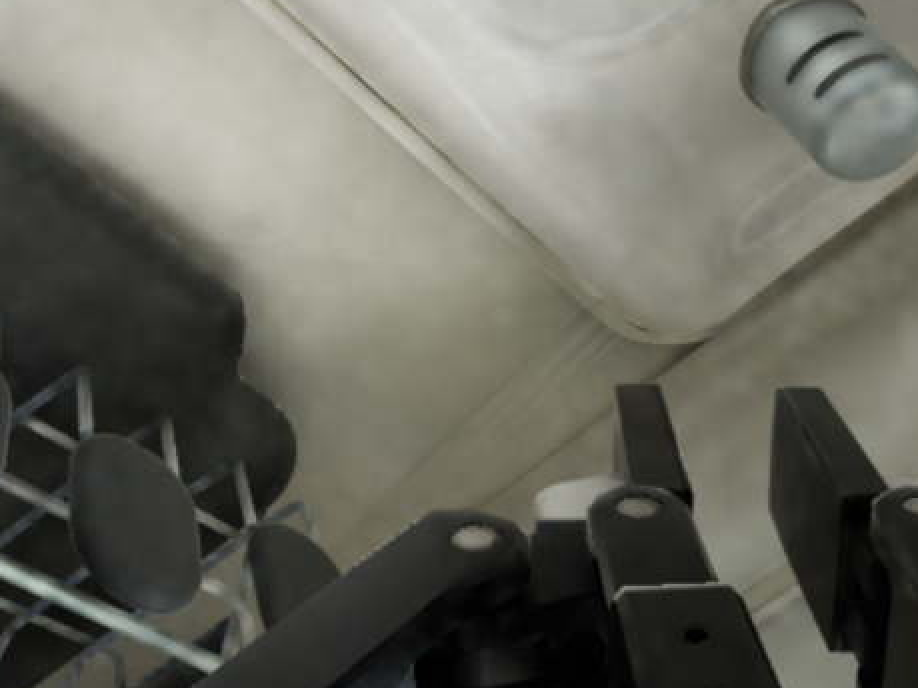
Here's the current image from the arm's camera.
Measured along the approach axis, the fingertips are short of the air gap cap at (877, 107) by 0.170 meters.
Centering the claw on the air gap cap at (877, 107) means moving it 0.074 meters right and 0.030 meters up.
In the pointing direction, the distance still to close between the jaws and the spot at pixel (71, 165) is 0.169 meters.
